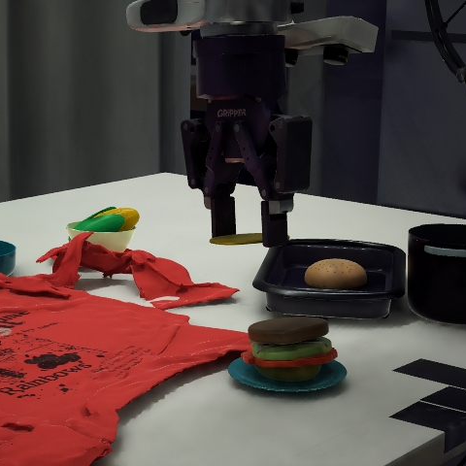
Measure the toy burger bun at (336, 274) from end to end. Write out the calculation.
True span ≈ 6.6 cm
Endpoints: (305, 274), (365, 274)
Span in the image = 365 − 305 = 60 px
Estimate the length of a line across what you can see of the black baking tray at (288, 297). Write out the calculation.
True span ≈ 15.1 cm
Endpoints: (257, 273), (405, 282)
Span in the image = √((405 − 257)² + (282 − 273)²) = 148 px
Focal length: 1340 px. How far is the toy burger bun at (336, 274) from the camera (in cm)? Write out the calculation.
Depth = focal length × true span ÷ span in the image = 1340 × 6.6 ÷ 60 = 147.4 cm
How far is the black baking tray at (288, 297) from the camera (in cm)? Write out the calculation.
Depth = focal length × true span ÷ span in the image = 1340 × 15.1 ÷ 148 = 136.7 cm
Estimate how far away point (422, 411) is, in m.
1.072
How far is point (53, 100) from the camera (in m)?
2.089
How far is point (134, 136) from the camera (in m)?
2.269
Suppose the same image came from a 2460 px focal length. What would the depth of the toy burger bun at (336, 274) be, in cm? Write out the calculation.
Depth = focal length × true span ÷ span in the image = 2460 × 6.6 ÷ 60 = 270.6 cm
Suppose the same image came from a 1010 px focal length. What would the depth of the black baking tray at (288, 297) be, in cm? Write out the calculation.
Depth = focal length × true span ÷ span in the image = 1010 × 15.1 ÷ 148 = 103.0 cm
